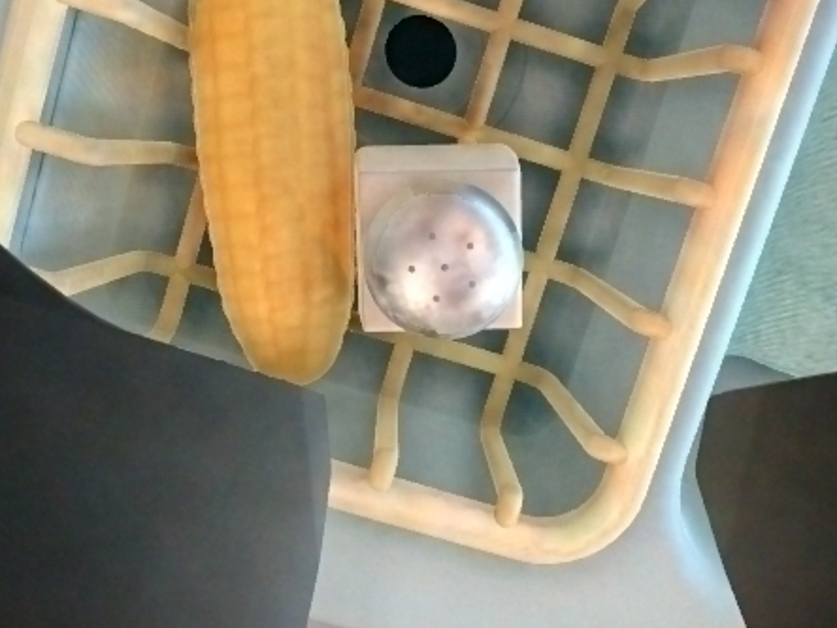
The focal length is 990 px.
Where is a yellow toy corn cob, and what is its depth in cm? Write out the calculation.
Position in the image: (289, 23)
Endpoints: (200, 163), (354, 150)
Size in the image = sqrt((354 - 200)**2 + (163 - 150)**2) = 155 px
True size ~ 3.1 cm
Distance from the camera = focal length * true size / size in the image = 990 * 3.1 / 155 = 19.8 cm
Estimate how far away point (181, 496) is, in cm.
5.5
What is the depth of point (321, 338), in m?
0.20
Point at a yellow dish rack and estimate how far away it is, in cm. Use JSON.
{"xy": [628, 474], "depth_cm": 18.2}
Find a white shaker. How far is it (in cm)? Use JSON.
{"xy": [466, 249], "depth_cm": 15.0}
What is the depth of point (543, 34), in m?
0.22
